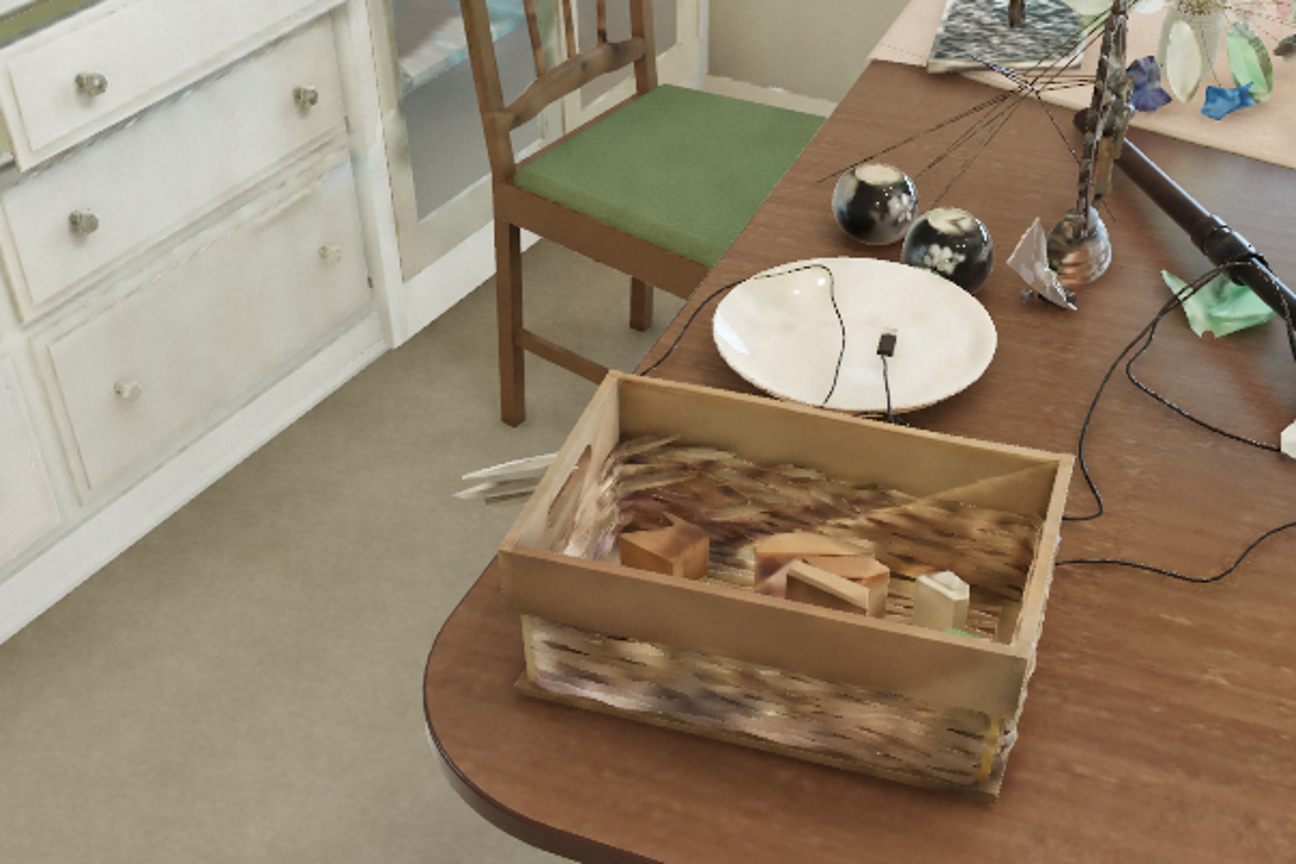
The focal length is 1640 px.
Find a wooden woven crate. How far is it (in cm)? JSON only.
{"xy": [830, 688], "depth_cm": 92.7}
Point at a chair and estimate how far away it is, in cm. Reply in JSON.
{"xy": [699, 157], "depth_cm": 230.1}
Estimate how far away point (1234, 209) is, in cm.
147.8
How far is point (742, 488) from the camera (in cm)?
108.1
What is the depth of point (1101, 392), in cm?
125.8
